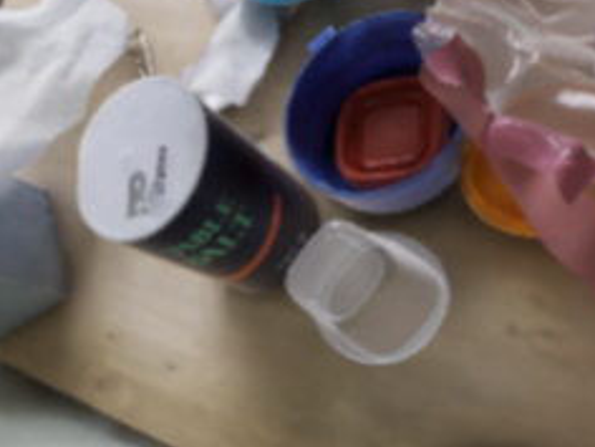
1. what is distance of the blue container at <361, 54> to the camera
Roughly 38.9cm.
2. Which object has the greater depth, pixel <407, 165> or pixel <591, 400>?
pixel <407, 165>
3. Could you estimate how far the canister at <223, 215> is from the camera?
Roughly 29.9cm from the viewpoint.
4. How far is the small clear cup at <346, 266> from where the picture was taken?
The small clear cup at <346, 266> sits about 29.8cm away.
